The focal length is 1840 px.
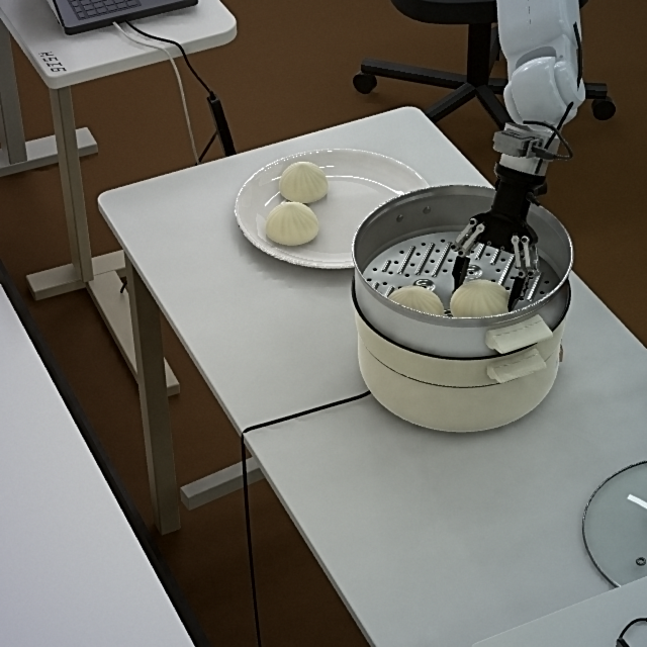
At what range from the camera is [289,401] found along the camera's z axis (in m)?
2.583

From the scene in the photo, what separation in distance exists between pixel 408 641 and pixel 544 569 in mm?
210

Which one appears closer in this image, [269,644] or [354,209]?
[354,209]

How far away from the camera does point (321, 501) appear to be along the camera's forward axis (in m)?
2.430

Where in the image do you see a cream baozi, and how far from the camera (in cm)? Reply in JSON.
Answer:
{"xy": [295, 232], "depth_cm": 283.1}

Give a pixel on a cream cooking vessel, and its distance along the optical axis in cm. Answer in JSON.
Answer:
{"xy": [459, 368], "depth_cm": 243.1}

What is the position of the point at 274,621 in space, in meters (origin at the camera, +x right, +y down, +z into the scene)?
(-0.087, 0.526, 3.247)

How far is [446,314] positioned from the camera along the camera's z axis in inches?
98.69

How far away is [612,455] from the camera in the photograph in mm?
2488

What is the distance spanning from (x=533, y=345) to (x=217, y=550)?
1.124 metres

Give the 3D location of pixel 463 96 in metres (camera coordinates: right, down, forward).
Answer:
(0.330, -0.535, 4.326)

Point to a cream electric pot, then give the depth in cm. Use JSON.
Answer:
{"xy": [488, 398], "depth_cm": 247.6}

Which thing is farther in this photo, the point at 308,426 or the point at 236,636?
the point at 236,636

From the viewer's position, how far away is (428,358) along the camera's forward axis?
7.972 feet

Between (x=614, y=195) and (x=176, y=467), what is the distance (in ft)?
4.237

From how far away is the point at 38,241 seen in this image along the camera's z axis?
13.508ft

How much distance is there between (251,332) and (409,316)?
0.370 m

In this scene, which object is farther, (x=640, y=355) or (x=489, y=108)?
(x=489, y=108)

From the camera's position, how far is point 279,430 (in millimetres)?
2538

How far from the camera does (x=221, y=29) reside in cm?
309.4
